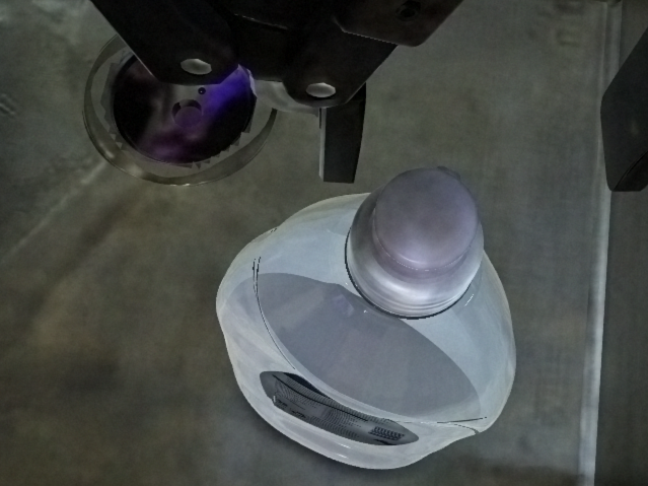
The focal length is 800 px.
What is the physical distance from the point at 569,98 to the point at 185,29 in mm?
422

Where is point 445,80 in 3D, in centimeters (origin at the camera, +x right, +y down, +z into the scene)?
(7.5, -10.0, 49.4)

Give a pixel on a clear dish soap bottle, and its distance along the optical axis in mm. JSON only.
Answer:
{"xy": [277, 296], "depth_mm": 223}

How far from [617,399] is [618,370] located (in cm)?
1.5

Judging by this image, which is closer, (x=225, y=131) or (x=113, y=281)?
(x=113, y=281)

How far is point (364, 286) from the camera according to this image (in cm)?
18.1

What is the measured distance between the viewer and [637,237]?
0.407 metres

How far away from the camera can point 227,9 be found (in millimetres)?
114

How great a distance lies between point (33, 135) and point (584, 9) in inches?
13.80

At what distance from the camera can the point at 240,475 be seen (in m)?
0.415

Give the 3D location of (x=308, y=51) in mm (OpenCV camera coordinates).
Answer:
(-2, -27, 112)

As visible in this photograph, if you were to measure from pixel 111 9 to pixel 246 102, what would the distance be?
40.6 cm

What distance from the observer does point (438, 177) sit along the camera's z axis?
167 mm

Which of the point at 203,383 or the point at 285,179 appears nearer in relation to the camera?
the point at 203,383

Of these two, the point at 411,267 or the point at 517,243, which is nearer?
the point at 411,267

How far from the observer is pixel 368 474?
1.366 ft

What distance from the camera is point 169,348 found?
437 mm

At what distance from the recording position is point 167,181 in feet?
1.546
